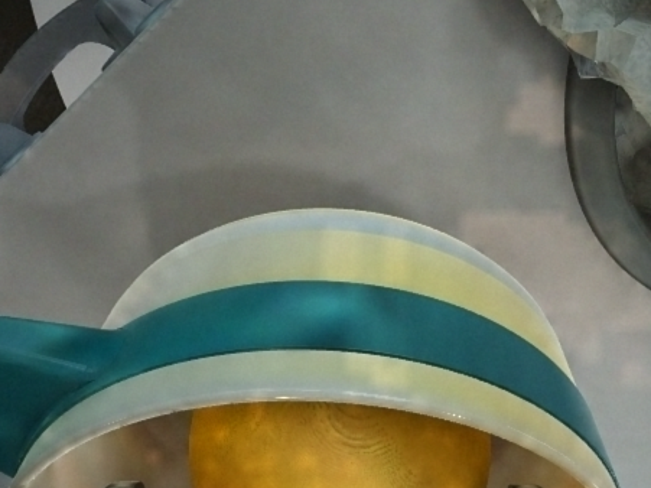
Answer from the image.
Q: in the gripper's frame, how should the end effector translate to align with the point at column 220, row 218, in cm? left by 3.2 centimeters; up by 3.3 centimeters
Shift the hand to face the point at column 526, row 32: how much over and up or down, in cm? right by 4.4 centimeters; up by 8.0 centimeters
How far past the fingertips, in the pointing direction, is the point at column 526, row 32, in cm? 5.6 centimeters
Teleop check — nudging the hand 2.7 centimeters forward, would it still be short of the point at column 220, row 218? yep
